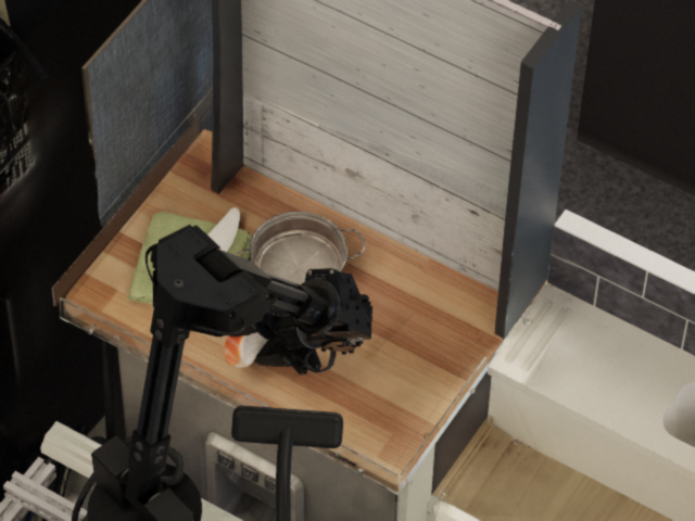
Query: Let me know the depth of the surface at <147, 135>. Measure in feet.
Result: 9.4 feet.
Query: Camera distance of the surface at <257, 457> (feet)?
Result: 9.3 feet.
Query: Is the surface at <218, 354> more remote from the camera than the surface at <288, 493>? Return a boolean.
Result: True
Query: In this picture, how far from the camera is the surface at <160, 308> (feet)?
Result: 7.7 feet.
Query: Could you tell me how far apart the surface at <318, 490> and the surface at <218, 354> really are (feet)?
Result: 0.6 feet.
